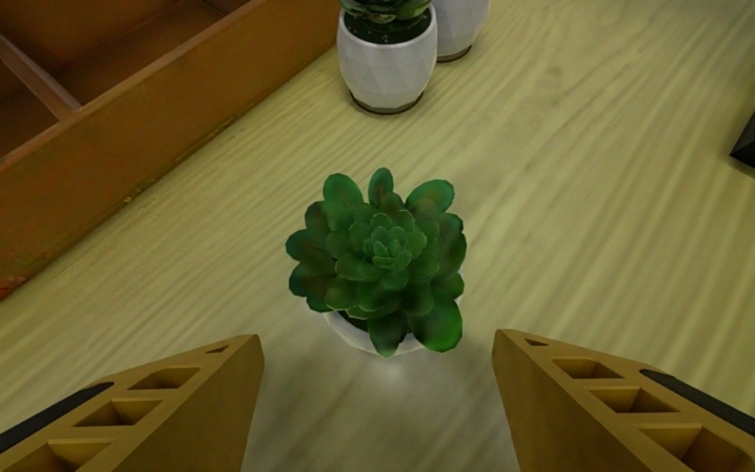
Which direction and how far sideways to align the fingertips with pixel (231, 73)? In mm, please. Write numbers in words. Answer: Eighty-six millimetres to the left.
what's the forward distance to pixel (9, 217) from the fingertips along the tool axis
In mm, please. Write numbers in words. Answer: Fifty-three millimetres.
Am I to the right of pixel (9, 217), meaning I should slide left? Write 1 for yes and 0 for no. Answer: 1
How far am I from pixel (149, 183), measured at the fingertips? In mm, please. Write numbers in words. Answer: One hundred seventy millimetres.
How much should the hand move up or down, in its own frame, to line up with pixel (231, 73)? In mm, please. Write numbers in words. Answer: Eighty-six millimetres up.
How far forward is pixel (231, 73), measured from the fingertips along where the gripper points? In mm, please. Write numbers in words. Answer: One hundred twenty-five millimetres.
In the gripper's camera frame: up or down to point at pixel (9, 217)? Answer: Up.
